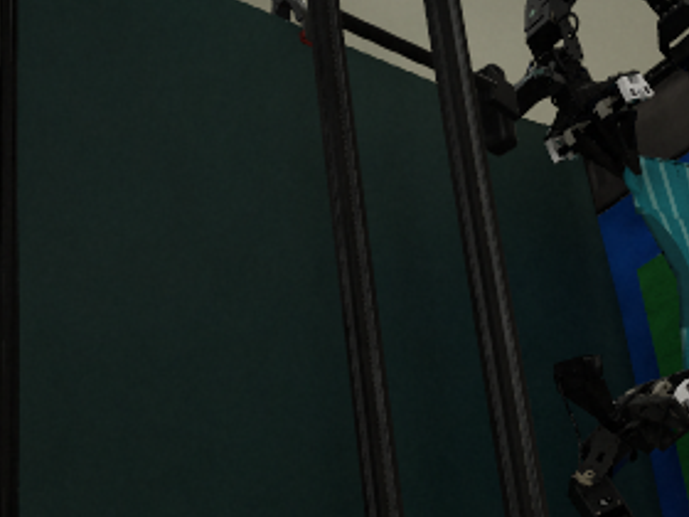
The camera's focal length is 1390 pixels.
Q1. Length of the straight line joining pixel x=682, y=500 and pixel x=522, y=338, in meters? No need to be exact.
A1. 0.3 meters

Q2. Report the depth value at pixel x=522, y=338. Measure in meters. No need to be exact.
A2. 2.1 meters

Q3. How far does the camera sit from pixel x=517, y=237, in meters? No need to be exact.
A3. 2.2 meters

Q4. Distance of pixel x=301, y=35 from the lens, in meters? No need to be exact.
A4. 2.1 meters

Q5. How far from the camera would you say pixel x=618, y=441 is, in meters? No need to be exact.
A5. 1.5 meters

